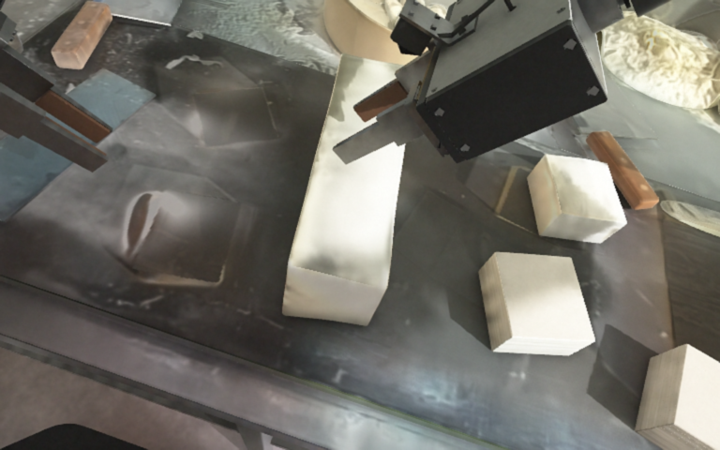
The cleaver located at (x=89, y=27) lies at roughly 50.0 cm from the camera.
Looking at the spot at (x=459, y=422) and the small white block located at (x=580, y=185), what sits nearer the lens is the spot at (x=459, y=422).
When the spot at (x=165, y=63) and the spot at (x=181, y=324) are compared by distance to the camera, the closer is the spot at (x=181, y=324).
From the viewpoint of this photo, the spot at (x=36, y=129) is 28.4 cm away.
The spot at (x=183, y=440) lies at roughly 103.2 cm from the camera.
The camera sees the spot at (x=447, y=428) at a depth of 36.0 cm.
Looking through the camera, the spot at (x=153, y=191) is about 43.1 cm away.
